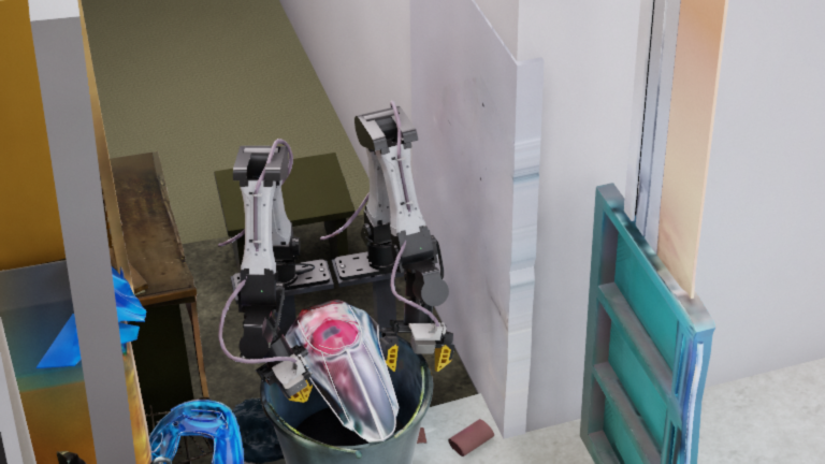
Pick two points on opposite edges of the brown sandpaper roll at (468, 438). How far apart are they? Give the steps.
True size ≈ 8.7 cm
Endpoints: (454, 448), (488, 426)
Apparent size = √((488 − 454)² + (448 − 426)²) = 40 px
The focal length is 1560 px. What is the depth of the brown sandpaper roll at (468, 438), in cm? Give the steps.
Depth = focal length × true size ÷ apparent size = 1560 × 8.7 ÷ 40 = 339.3 cm
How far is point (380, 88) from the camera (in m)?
3.726
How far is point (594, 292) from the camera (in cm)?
300.9
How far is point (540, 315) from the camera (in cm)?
310.6
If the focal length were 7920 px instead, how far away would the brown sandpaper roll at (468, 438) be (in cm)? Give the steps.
Depth = focal length × true size ÷ apparent size = 7920 × 8.7 ÷ 40 = 1722.6 cm
